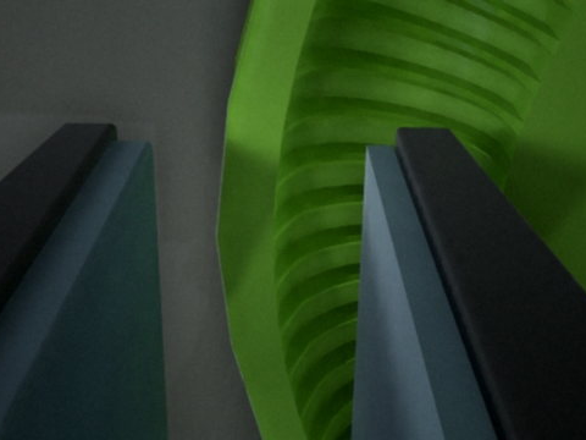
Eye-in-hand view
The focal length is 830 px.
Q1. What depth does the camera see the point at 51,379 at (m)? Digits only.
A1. 0.037

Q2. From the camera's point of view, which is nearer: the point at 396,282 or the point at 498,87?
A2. point at 396,282

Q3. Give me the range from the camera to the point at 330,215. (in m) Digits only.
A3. 0.083

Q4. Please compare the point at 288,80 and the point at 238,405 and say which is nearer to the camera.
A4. point at 288,80

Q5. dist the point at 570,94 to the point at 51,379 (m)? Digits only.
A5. 0.049

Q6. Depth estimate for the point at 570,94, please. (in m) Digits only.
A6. 0.068

